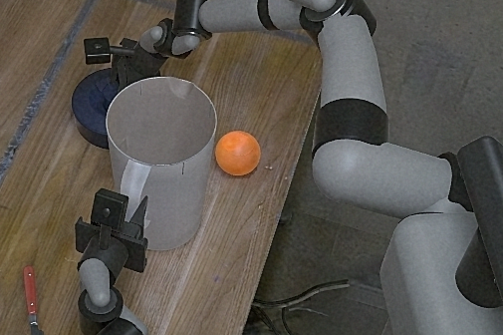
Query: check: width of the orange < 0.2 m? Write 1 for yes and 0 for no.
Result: 1
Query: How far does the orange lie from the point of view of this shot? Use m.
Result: 1.60 m
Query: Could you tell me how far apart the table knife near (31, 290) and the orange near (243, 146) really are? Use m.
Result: 0.42 m
